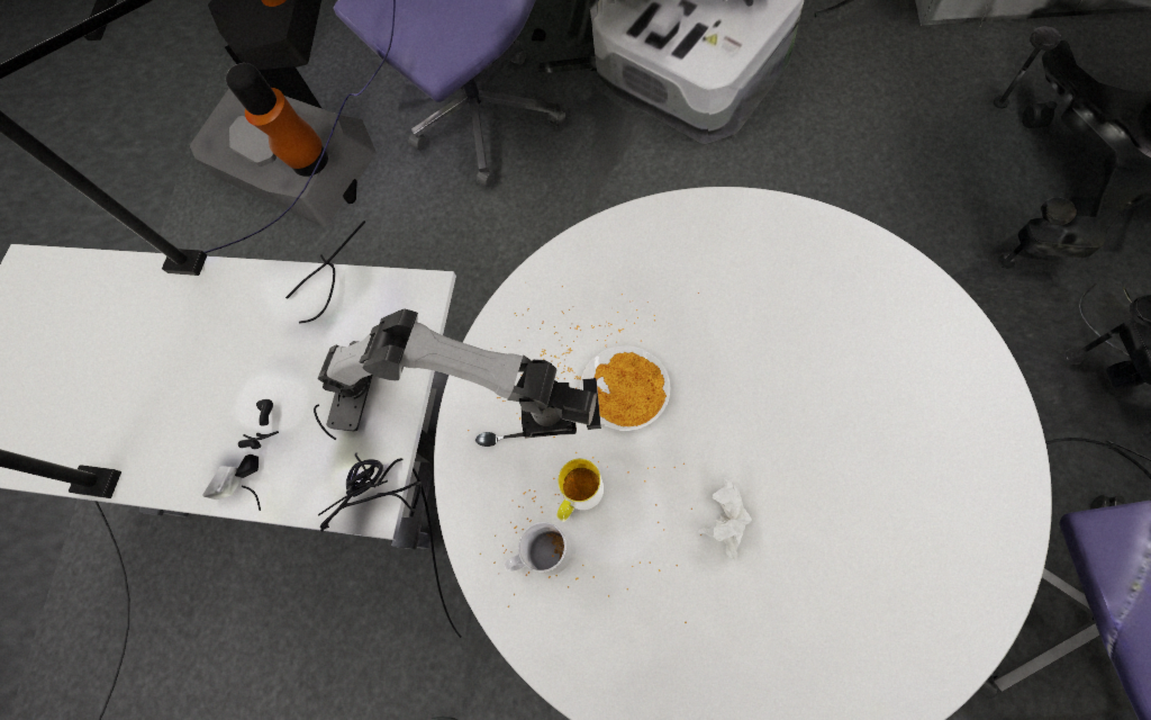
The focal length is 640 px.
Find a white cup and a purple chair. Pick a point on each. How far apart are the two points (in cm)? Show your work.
White cup: at (576, 478), depth ~ 126.4 cm
Purple chair: at (460, 32), depth ~ 202.7 cm
Gap in the image plane ~ 131.5 cm
Depth gap = 202.7 - 126.4 = 76.3 cm
Distance = sqrt(gap in the image plane**2 + depth gap**2) = sqrt(131.5**2 + 76.3**2) = 152.0 cm
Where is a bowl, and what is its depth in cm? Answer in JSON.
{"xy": [601, 359], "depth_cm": 137.8}
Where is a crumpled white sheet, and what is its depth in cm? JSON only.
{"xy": [735, 516], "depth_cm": 121.6}
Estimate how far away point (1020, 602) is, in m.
1.13
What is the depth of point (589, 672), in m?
1.17
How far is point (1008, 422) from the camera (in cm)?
124.5
